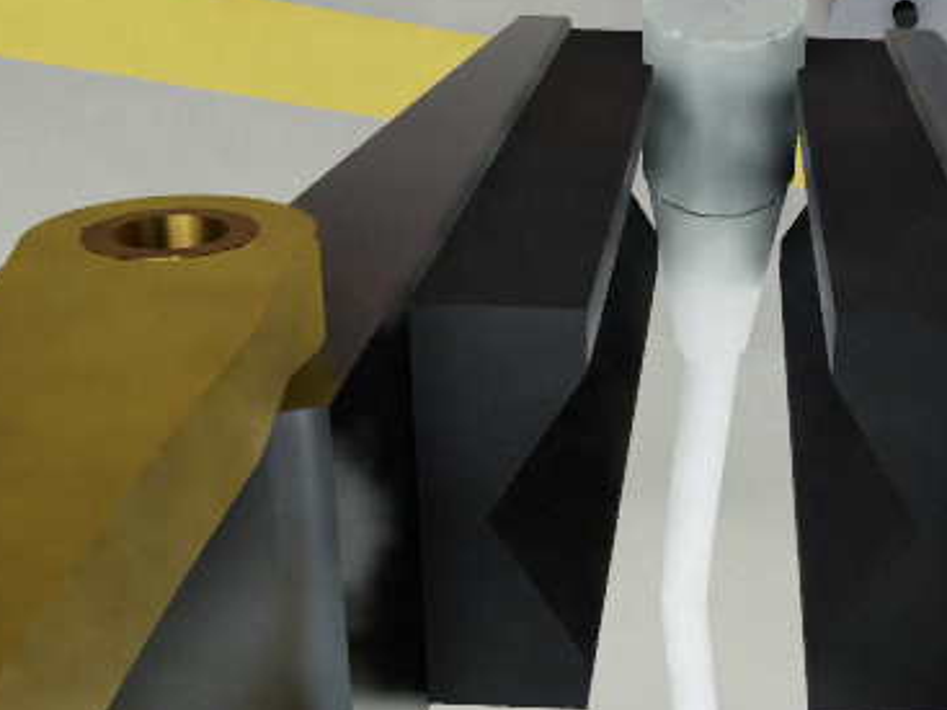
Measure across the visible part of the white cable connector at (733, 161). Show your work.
True span ~ 1.2 cm
Edge pixels: (642, 161), (794, 161)
Apparent span = 794 - 642 = 152 px
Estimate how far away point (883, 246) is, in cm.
7.4
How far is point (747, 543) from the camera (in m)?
1.43
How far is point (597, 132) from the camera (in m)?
0.09
